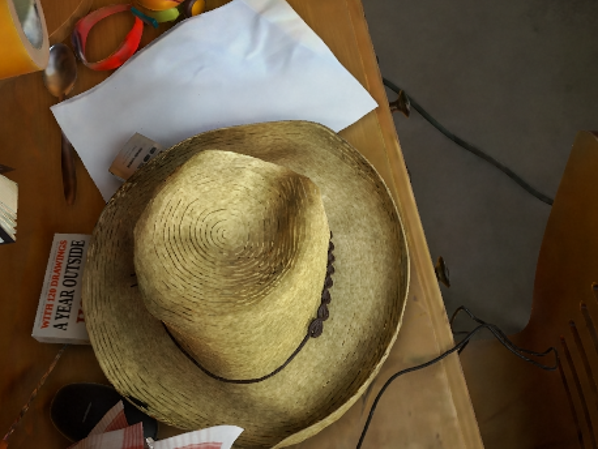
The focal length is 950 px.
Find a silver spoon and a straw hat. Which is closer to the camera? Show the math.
Silver spoon: at (58, 72), depth ~ 104.3 cm
Straw hat: at (263, 218), depth ~ 78.1 cm
Compare the depths: 78.1 < 104.3
Answer: straw hat
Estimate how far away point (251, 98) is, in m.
0.97
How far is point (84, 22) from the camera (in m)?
1.05
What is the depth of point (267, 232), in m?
0.78
